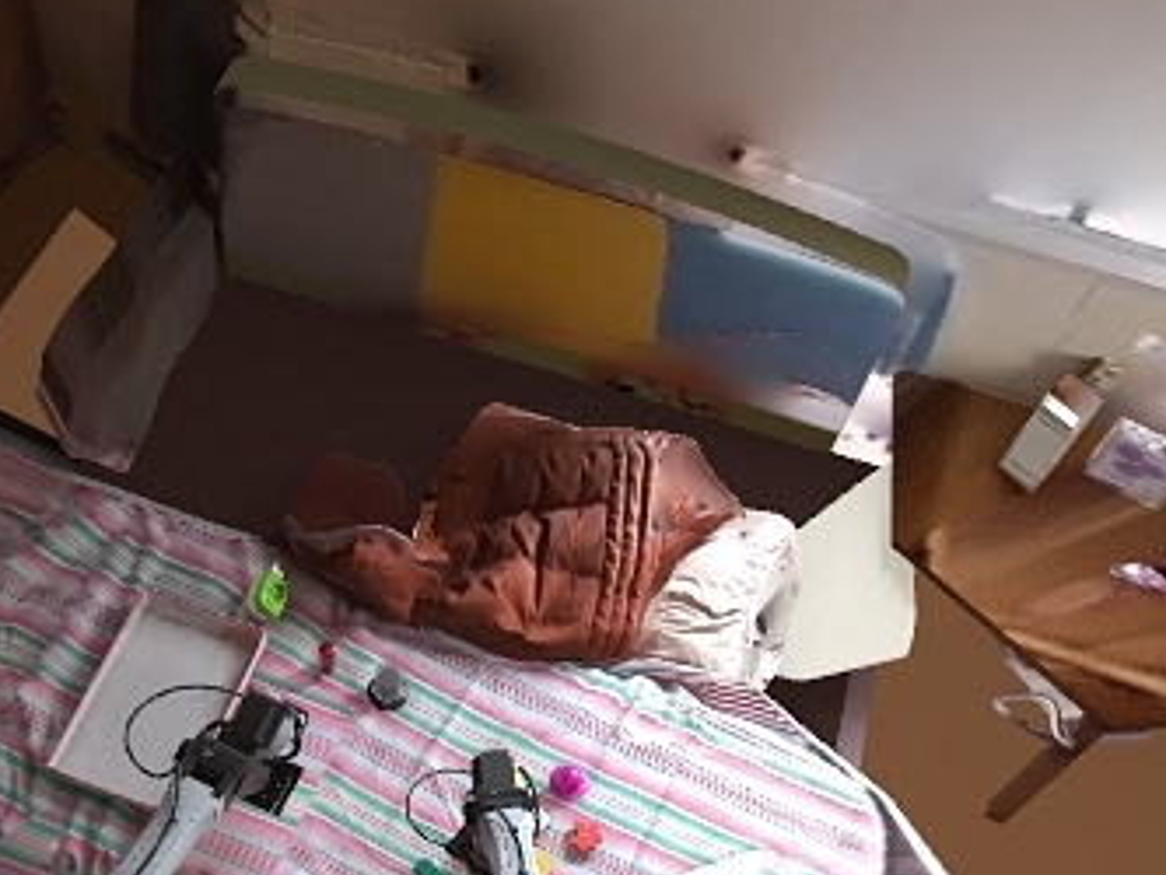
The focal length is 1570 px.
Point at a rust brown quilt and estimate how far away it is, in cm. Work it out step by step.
Pixel: (586, 572)
Endpoints: (421, 516), (678, 562)
Size in pixels = √((678 - 421)² + (562 - 516)²) = 261 px
Actual size ≈ 40.8 cm
Depth = focal length × actual size / size in pixels = 1570 × 40.8 / 261 = 245.4 cm
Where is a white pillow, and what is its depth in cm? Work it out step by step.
Pixel: (758, 561)
Endpoints: (676, 570), (791, 611)
Size in pixels = √((791 - 676)² + (611 - 570)²) = 122 px
Actual size ≈ 20.3 cm
Depth = focal length × actual size / size in pixels = 1570 × 20.3 / 122 = 261.2 cm
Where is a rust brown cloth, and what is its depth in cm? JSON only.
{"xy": [351, 540], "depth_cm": 231.5}
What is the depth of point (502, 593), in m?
2.35
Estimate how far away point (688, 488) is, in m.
2.44
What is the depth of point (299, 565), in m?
2.40
